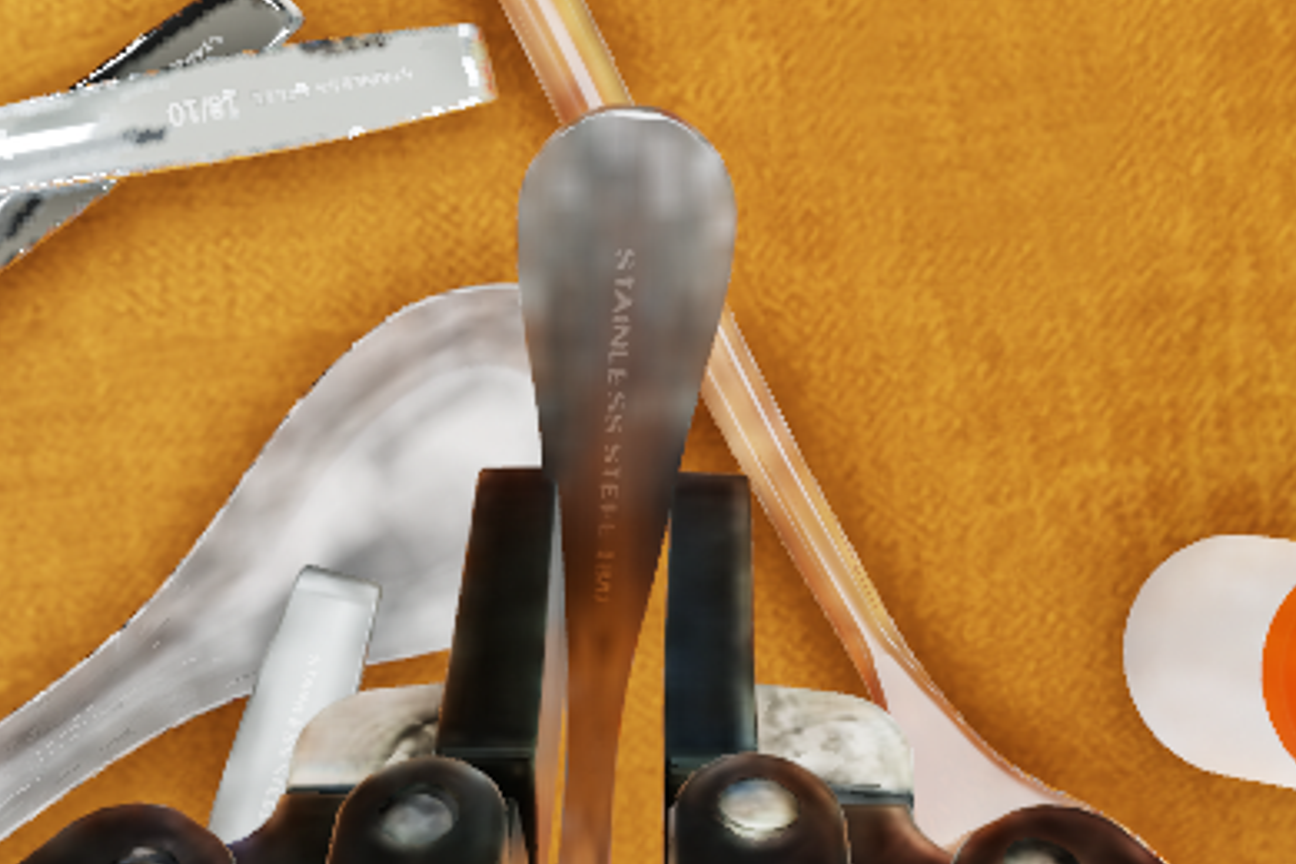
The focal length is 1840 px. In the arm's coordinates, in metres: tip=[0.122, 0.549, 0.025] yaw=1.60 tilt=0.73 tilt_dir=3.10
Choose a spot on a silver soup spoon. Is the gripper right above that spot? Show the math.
Silver soup spoon: at (350, 490)
Spot straight below the gripper: (590, 588)
Gap right in the image ≈ -0.033 m
Gap up in the image ≈ 0.014 m
Image right, in the arm's axes = (cos(yaw), sin(yaw)) = (cos(1.60), sin(1.60)) = (-0.029, 1.000)
Image up, in the arm's axes = (-sin(yaw), cos(yaw)) = (-1.000, -0.029)
Move = gap right × image right + gap up × image up = -0.033 × (-0.029, 1.000) + 0.014 × (-1.000, -0.029) = (-0.013, -0.033) m
Goal = tip + move = (0.122, 0.549) + (-0.013, -0.033) = (0.109, 0.516) m
Length of the move = √((-0.013)² + (-0.033)²) = 0.035 m
Lined up (within 0.02 m)? 0.035 ≥ 0.02, so no
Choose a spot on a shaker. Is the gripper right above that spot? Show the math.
Shaker: at (1247, 633)
Spot straight below the gripper: (590, 588)
Gap right in the image ≈ 0.078 m
Gap up in the image ≈ -0.005 m
Image right, in the arm's axes = (cos(yaw), sin(yaw)) = (cos(1.60), sin(1.60)) = (-0.029, 1.000)
Image up, in the arm's axes = (-sin(yaw), cos(yaw)) = (-1.000, -0.029)
Move = gap right × image right + gap up × image up = 0.078 × (-0.029, 1.000) + (-0.005) × (-1.000, -0.029) = (0.003, 0.078) m
Goal = tip + move = (0.122, 0.549) + (0.003, 0.078) = (0.125, 0.627) m
Length of the move = √(0.003² + 0.078²) = 0.078 m
Lined up (within 0.02 m)? 0.078 ≥ 0.02, so no
